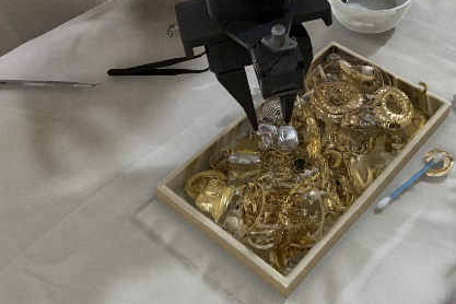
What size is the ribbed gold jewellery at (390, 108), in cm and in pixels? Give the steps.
True size ≈ 3.4 cm
Opposite edges: (374, 100), (411, 118)
Size in pixels = √((411 − 374)² + (118 − 100)²) = 41 px
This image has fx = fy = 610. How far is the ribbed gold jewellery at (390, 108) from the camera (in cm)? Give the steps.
Distance from the camera = focal length × true size ÷ size in pixels = 610 × 3.4 ÷ 41 = 50.6 cm
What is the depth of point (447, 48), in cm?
58.2
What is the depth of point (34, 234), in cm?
43.5
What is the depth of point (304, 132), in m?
0.491
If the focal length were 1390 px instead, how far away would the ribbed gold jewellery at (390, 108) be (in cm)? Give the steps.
Distance from the camera = focal length × true size ÷ size in pixels = 1390 × 3.4 ÷ 41 = 115.3 cm
